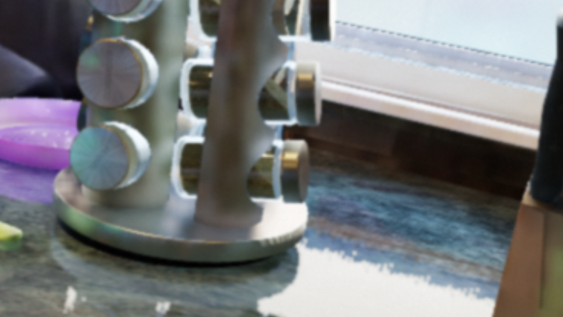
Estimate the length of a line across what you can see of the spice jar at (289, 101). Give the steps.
Physical size ≈ 4.2 cm
Opposite edges: (289, 124), (291, 61)
Apparent size = sqrt((291 - 289)^2 + (124 - 61)^2) = 63 px
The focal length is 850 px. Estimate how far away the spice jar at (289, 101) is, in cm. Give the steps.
Depth = focal length * physical size / apparent size = 850 * 4.2 / 63 = 56.7 cm
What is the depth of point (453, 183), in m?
0.91
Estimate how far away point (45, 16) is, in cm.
95.5
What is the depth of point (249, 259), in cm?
59.6
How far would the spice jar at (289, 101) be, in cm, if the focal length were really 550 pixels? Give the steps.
Depth = focal length * physical size / apparent size = 550 * 4.2 / 63 = 36.7 cm
